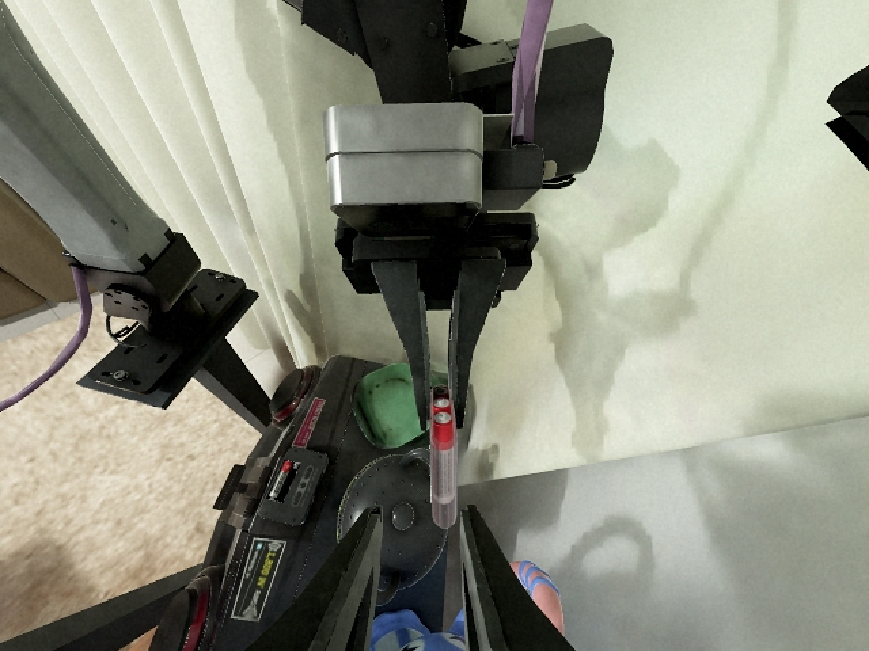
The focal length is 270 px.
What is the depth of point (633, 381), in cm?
20.8
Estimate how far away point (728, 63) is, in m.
0.180
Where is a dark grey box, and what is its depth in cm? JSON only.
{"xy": [304, 465], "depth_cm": 38.2}
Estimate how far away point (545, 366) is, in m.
0.350
